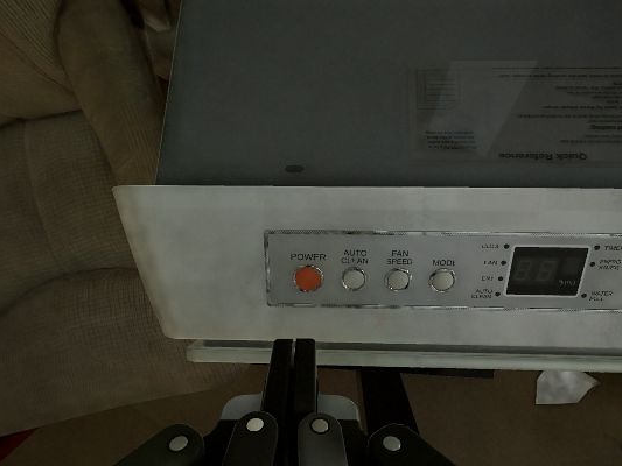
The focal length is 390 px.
[request] how far away is the spot at column 488, row 195 from the camera in this shot
[reply] 20.6 cm
[request] What depth does the camera see the spot at column 1, row 308 at?
[reply] 65.2 cm
[request] Compute the depth of the spot at column 481, row 77 in camera coordinates.
[reply] 23.1 cm
